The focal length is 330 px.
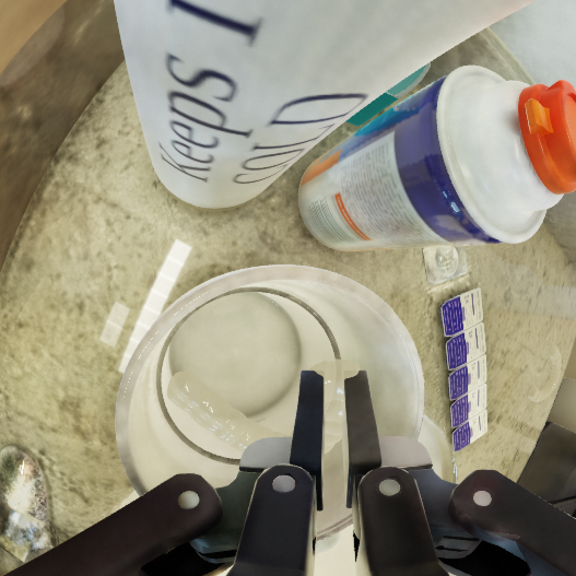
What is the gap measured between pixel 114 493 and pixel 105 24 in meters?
0.263

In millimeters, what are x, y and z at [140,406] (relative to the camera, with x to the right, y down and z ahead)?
(-45, 35, 89)

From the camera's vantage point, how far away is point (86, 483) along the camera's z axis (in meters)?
0.160

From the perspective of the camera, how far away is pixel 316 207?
0.545 ft

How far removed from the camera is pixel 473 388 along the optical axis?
24.0cm

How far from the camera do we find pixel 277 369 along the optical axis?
172mm

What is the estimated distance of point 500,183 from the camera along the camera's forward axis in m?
0.076

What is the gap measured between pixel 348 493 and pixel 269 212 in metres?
0.152

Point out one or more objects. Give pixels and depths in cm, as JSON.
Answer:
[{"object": "red capped bottle", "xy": [458, 130], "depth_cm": 7.8}, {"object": "blister strip", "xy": [468, 347], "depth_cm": 23.1}, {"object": "dental retainer", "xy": [232, 432], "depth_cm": 11.4}]

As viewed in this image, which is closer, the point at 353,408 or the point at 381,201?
the point at 353,408

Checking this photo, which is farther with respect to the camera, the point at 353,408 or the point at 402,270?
the point at 402,270

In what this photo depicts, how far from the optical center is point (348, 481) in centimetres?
6.6

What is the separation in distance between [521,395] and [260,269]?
13.76 inches

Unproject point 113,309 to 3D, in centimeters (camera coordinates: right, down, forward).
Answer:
(-9.6, 1.2, 16.4)

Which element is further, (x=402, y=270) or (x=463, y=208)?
(x=402, y=270)

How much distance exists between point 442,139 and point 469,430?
0.268m

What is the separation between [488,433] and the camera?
26.6 centimetres

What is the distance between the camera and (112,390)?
16.5 centimetres
